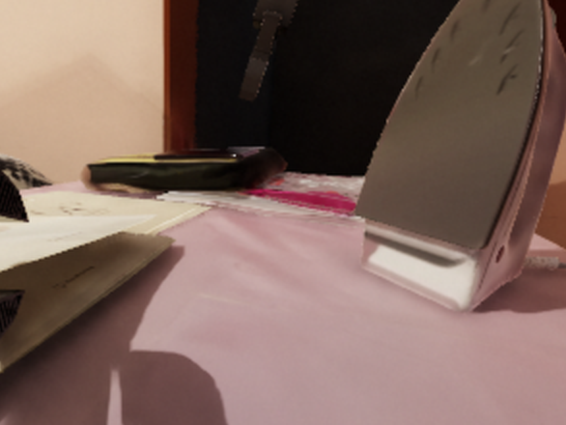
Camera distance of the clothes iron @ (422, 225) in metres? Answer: 0.317
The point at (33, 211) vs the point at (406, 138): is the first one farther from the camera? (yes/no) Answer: Yes.
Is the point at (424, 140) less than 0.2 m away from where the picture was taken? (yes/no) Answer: No.
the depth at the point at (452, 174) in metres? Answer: 0.309
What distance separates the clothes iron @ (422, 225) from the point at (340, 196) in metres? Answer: 0.283
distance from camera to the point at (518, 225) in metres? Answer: 0.367
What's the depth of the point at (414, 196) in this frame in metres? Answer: 0.328
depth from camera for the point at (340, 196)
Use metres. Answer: 0.597
